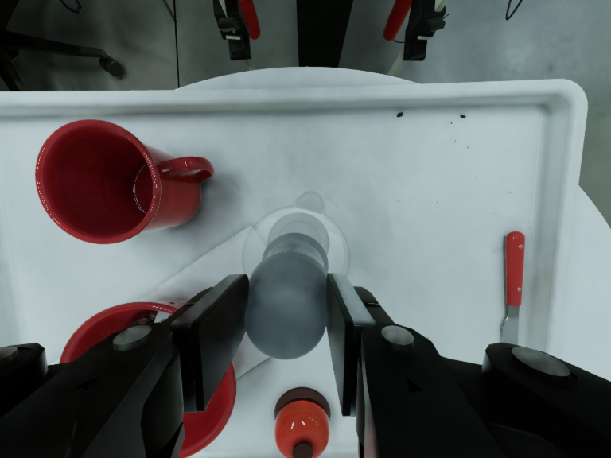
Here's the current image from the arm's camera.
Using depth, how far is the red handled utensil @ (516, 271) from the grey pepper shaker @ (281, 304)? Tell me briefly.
The red handled utensil @ (516, 271) and the grey pepper shaker @ (281, 304) are 29.8 centimetres apart.
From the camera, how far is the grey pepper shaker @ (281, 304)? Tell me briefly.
In camera coordinates, the grey pepper shaker @ (281, 304) has a depth of 6.6 centimetres.
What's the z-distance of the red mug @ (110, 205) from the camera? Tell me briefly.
The distance between the lens and the red mug @ (110, 205) is 20.2 centimetres.
